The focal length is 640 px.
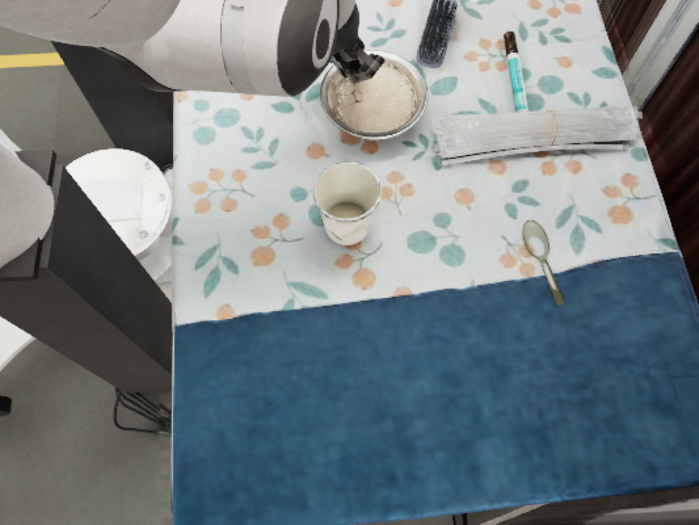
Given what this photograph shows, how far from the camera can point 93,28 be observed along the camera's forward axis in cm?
30.1

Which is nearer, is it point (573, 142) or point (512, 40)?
point (573, 142)

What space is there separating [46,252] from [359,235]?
1.223ft

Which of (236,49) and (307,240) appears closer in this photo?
(236,49)

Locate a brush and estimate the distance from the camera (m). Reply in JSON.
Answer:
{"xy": [433, 36], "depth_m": 0.846}

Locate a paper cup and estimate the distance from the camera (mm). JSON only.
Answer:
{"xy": [352, 197], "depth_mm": 761}

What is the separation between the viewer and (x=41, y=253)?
2.492ft

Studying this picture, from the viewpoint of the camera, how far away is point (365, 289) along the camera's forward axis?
2.422 feet

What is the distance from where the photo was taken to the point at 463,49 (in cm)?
87.4

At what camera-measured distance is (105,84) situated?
1216mm

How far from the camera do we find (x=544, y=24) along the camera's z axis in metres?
0.89

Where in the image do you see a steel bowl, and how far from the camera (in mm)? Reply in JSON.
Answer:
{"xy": [331, 99], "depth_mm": 811}

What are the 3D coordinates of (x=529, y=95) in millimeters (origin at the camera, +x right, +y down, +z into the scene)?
(236, -220, 844)

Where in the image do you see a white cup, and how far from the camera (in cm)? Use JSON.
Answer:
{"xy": [352, 236], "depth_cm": 73.4}

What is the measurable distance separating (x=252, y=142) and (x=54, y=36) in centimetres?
51.7

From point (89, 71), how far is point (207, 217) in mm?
589

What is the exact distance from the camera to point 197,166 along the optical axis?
0.80m

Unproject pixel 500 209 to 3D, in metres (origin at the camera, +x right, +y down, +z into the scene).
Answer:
(0.183, -0.064, 0.778)

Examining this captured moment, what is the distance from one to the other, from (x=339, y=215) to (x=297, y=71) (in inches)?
10.60

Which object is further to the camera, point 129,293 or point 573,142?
point 129,293

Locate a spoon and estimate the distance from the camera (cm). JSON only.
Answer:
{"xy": [529, 230], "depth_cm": 76.3}

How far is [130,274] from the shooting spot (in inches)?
41.32
